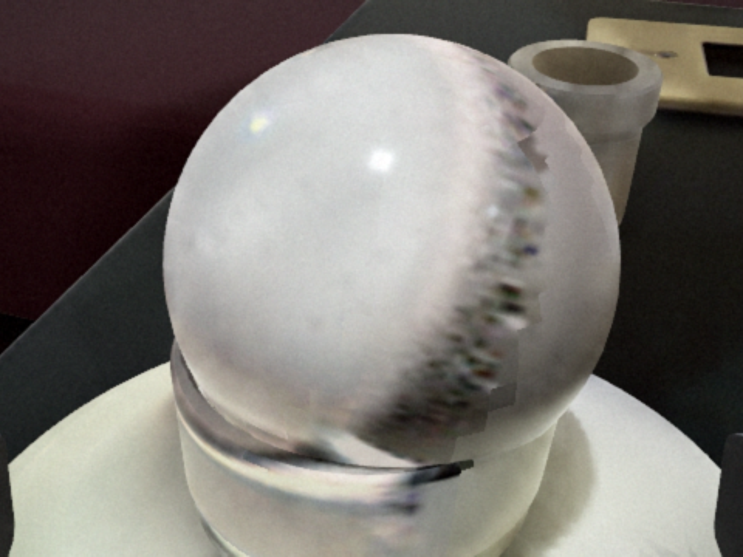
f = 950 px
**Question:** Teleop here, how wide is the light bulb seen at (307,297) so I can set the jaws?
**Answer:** Around 52 mm

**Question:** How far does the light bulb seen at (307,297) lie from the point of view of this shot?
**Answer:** Around 98 mm

